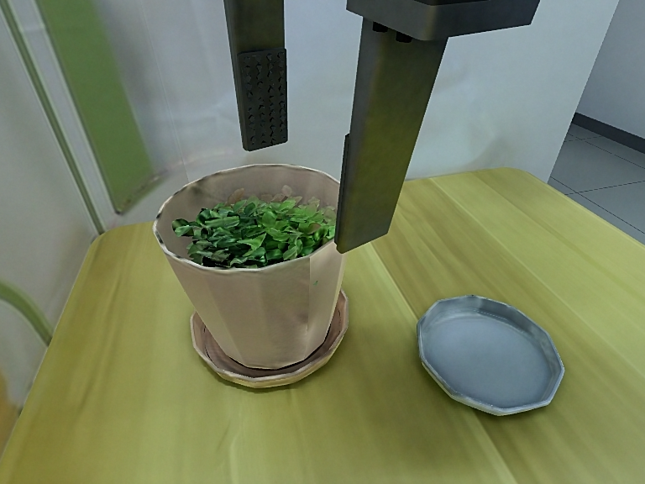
Taking 18 cm as the threshold, is the blue saucer seen at (510, 373) beyond it from the camera? Write 1 for yes and 0 for no.

1

Report the point-to-point distance between the pink saucer seen at (228, 365) and the spot at pixel (189, 215). I need it in cm. No need to be exact. Reply in plain English.

About 13 cm.

Where along the depth axis is the pink pot seen at (239, 261), counting from the camera in cm? No need to be exact. Reply in plain English.

About 21 cm.

I want to know how far the pink saucer seen at (228, 365) is from the camera. I need it in cm. No need to be exact. Reply in plain English.

Around 30 cm.

I need to know which is nearer the camera, the spot at pixel (259, 51) or the spot at pixel (242, 275). Reply in plain English.

The spot at pixel (259, 51) is in front.

